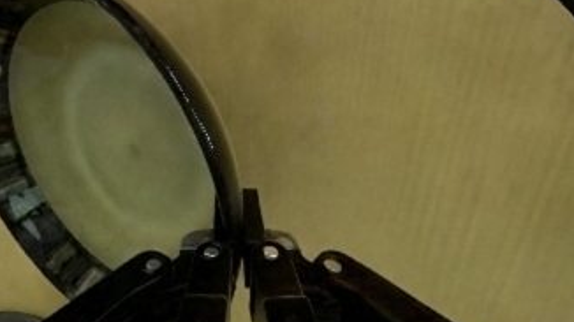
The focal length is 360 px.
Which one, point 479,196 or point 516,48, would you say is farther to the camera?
point 479,196

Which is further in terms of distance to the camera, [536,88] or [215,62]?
[215,62]

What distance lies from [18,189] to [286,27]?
0.203 m

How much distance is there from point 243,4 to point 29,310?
18.71 inches

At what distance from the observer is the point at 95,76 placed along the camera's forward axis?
186mm

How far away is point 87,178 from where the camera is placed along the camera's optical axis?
0.226 m

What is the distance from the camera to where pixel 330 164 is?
22.0cm

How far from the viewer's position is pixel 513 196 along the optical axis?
8.01 inches

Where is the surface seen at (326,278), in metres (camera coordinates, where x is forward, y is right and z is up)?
(0.110, 0.009, -0.035)

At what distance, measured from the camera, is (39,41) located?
0.171m

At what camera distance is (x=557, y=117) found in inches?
7.24

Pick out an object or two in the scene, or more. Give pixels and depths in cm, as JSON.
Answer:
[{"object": "bowl", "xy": [83, 94], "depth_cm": 19.6}]

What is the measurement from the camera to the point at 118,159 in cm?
20.8

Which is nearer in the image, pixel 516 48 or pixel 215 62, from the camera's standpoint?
pixel 516 48

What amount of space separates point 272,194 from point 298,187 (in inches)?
0.76

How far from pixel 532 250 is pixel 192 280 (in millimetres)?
188

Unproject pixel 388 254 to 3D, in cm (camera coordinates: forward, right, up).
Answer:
(23.6, 5.6, -5.7)

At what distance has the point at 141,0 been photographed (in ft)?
0.672
